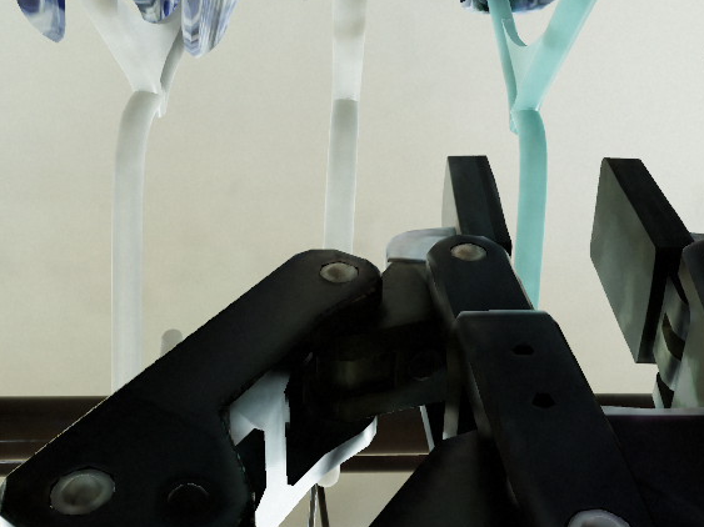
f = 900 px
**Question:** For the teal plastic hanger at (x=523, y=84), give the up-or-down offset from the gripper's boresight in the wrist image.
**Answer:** Should be 0.3 in up.

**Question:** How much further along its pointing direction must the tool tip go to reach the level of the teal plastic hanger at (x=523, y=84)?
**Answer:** 2.1 in forward.

